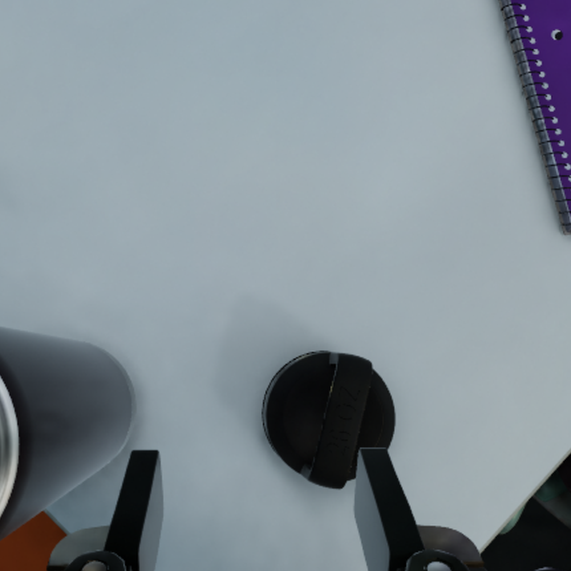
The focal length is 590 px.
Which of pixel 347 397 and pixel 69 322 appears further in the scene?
pixel 69 322

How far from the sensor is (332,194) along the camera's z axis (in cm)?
39.7

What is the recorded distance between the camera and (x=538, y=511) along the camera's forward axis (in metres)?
1.109

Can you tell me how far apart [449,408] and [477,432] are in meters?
0.023

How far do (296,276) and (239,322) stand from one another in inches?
1.87

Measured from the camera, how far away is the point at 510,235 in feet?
1.321

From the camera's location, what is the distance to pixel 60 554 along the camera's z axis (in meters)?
0.116

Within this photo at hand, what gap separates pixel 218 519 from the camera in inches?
14.26

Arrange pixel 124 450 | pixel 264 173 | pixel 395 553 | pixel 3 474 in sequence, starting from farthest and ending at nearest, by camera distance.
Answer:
pixel 264 173 > pixel 124 450 > pixel 3 474 > pixel 395 553

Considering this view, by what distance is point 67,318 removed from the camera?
37.2 centimetres

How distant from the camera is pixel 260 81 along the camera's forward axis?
0.405 metres

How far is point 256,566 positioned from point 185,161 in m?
0.264

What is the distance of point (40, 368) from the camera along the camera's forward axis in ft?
0.688

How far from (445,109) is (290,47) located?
0.368 feet

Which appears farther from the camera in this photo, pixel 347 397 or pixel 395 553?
pixel 347 397

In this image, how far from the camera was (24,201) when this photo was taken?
381mm

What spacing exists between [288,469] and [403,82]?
26.6cm

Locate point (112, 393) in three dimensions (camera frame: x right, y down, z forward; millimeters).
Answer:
(-91, 57, 302)

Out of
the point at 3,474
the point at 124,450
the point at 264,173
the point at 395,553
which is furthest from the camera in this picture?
the point at 264,173

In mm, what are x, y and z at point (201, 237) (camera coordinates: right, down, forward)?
(-56, -31, 387)

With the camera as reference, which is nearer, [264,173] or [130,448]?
[130,448]

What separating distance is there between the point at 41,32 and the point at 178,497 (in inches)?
12.61

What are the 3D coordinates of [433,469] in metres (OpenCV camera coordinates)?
(0.093, 0.117, 0.377)
